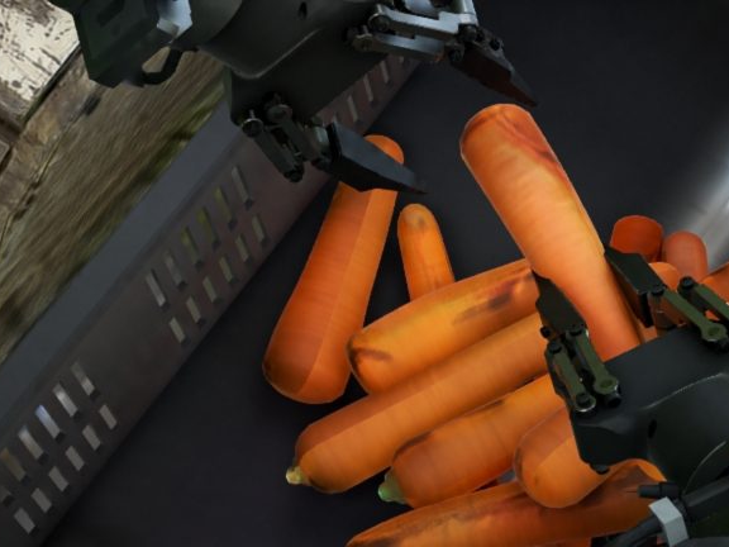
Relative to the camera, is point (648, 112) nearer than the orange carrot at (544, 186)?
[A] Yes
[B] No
[B]
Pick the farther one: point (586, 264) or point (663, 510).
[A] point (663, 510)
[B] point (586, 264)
[B]
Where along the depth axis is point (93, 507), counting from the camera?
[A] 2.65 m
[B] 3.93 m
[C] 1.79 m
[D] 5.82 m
[C]
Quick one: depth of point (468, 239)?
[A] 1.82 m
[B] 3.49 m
[A]
